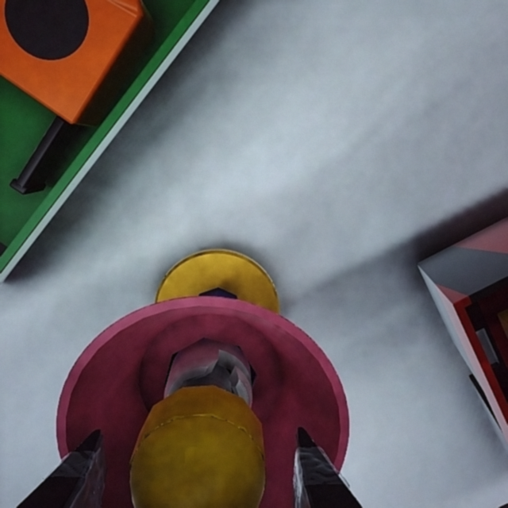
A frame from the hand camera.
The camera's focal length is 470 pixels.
Estimate depth: pixel 424,115. I need it in m. Roughly is fine.
roughly 0.19 m
Quick one: is pixel 424,115 leftward of the tool tip?
no
Give the end-effector-frame move to pixel 175,350, all three parts. I need it in m. Roughly is fine.
left 0.01 m, up 0.00 m, forward 0.03 m
Find: distance between gripper tips and pixel 249,14. I need it in m. Roughly is fine.
roughly 0.15 m
Should the arm shift up or down, in the image from its camera, to be aimed at pixel 424,115?
up
